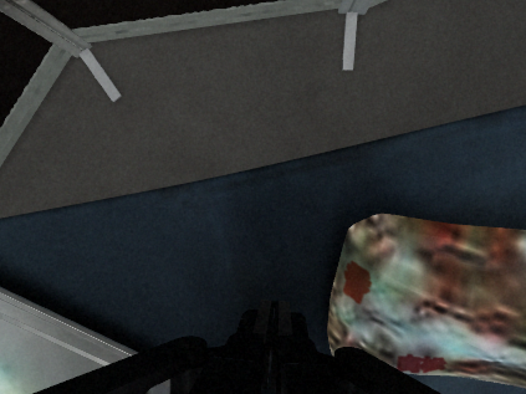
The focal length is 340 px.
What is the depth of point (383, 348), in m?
0.180
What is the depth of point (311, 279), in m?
0.211
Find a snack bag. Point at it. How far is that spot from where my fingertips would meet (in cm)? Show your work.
Where the fingertips would meet: at (273, 327), depth ≈ 15.3 cm
Snack bag: at (444, 291), depth ≈ 16.5 cm
Forward = object depth - fingertip depth = 16.5 - 15.3 = 1.2 cm
Right of the fingertips ≈ 8.3 cm
Down from the fingertips ≈ -1.4 cm
Straight-line distance = √(forward² + right² + down²) = √(1.2² + 8.3² + (-1.4)²) = 8.5 cm
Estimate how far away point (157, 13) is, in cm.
73.1
